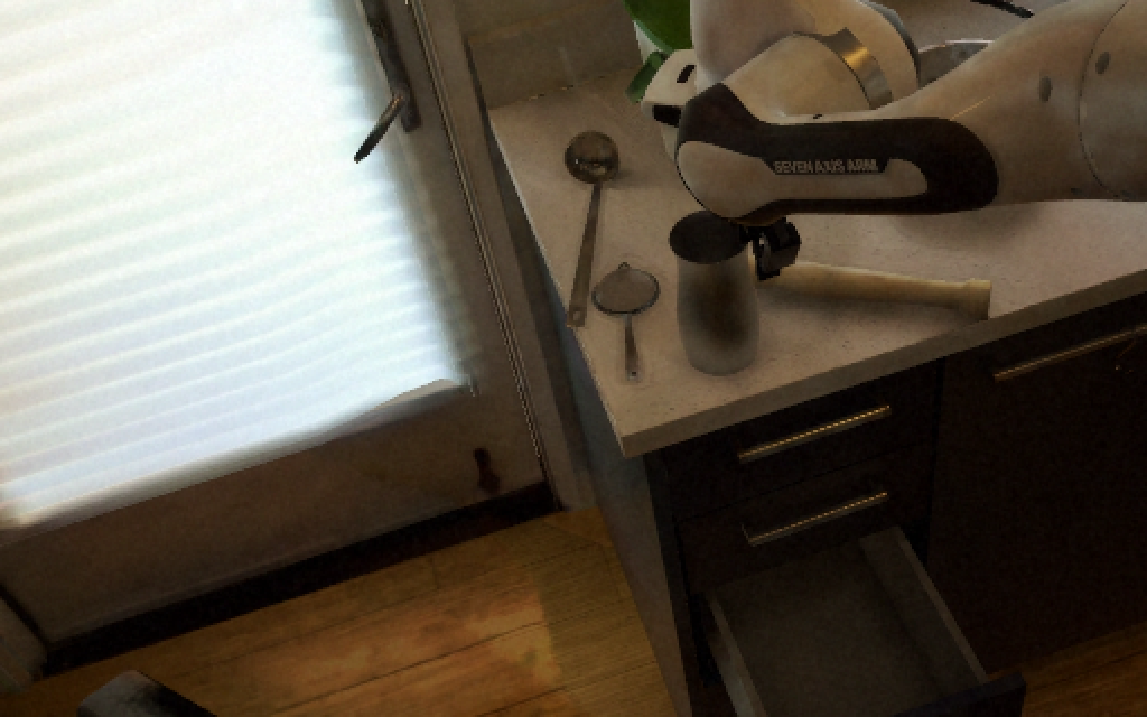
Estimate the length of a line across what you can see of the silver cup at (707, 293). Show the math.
Physical span: about 7.7 cm
Opposite edges: (677, 297), (754, 288)
Span in the image = sqrt((754 - 677)^2 + (297 - 288)^2) = 78 px
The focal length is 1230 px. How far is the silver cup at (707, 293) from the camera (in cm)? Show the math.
Depth = focal length * physical span / span in the image = 1230 * 7.7 / 78 = 121.4 cm
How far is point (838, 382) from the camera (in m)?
1.27
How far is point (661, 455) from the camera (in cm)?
133.2
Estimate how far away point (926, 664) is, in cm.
159.4
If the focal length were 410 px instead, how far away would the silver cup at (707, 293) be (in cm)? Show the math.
Depth = focal length * physical span / span in the image = 410 * 7.7 / 78 = 40.5 cm
